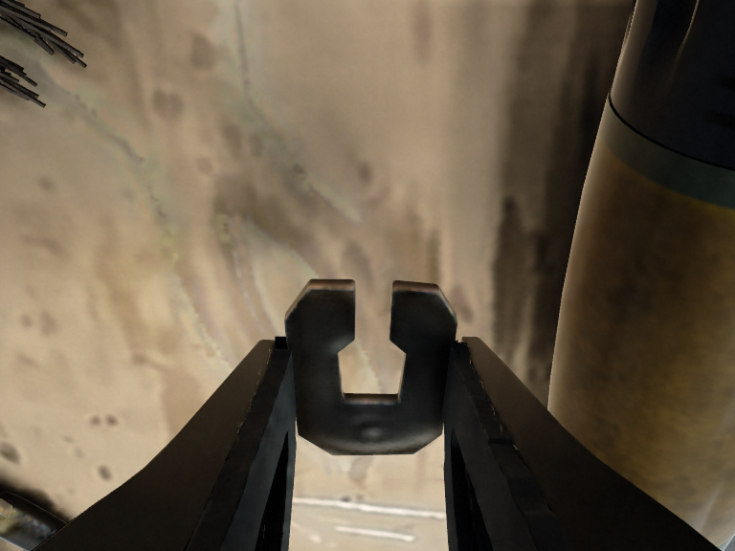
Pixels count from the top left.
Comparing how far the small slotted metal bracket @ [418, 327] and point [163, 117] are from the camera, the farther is point [163, 117].
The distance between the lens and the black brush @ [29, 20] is 91 millimetres.
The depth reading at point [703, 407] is 102 millimetres.
